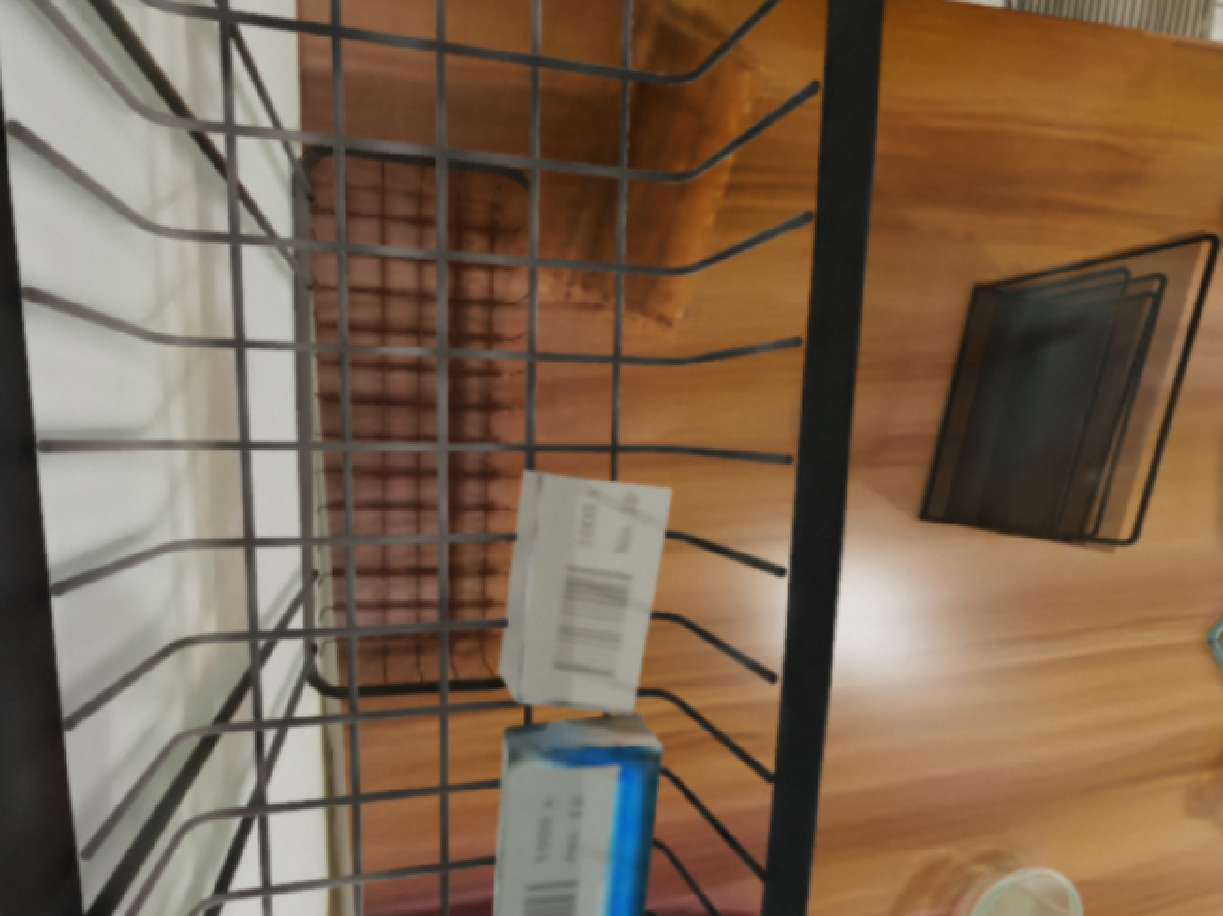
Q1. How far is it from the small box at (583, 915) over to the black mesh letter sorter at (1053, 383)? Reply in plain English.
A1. approx 43.1 centimeters

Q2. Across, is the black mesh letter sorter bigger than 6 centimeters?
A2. yes

